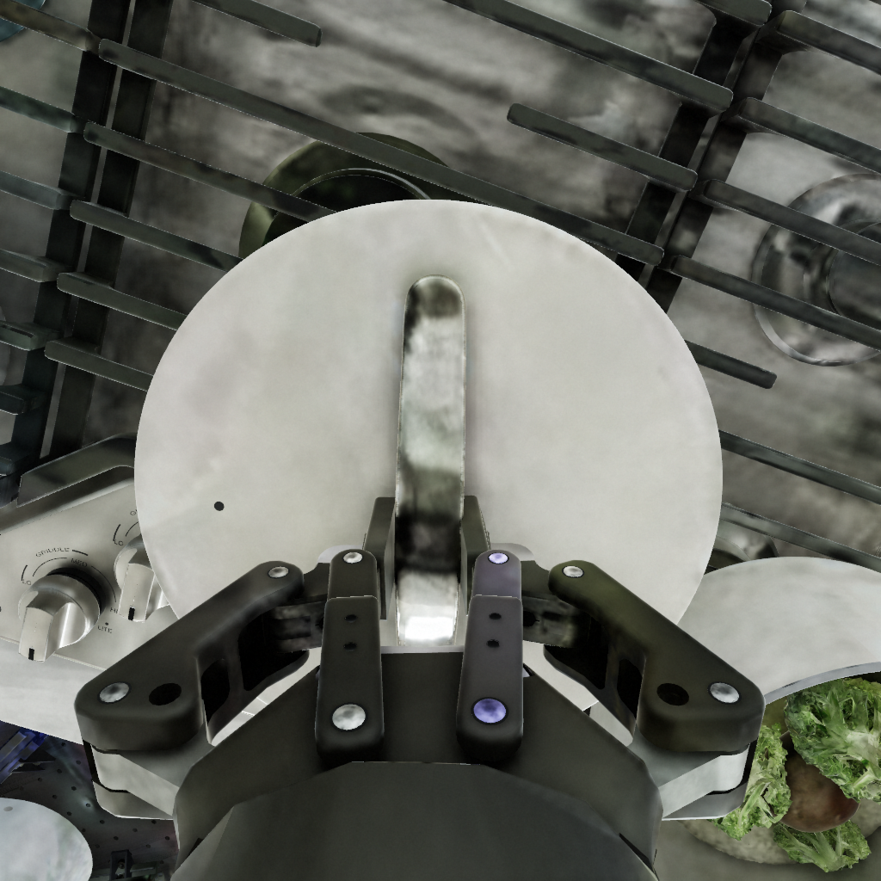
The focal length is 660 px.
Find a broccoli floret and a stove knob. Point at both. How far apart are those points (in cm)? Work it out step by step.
Broccoli floret: at (769, 740), depth ≈ 31.9 cm
Stove knob: at (62, 598), depth ≈ 37.7 cm
Gap across the image ≈ 37.8 cm
Depth gap = 37.7 - 31.9 = 5.8 cm
Distance = sqrt(gap across the image^2 + depth gap^2) = sqrt(37.8^2 + 5.8^2) = 38.2 cm
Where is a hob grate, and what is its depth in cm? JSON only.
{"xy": [755, 73], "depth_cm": 30.6}
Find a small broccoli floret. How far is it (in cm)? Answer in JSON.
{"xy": [803, 845], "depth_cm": 35.8}
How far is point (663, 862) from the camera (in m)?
0.358
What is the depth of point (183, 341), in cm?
21.2
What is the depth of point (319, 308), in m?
0.209
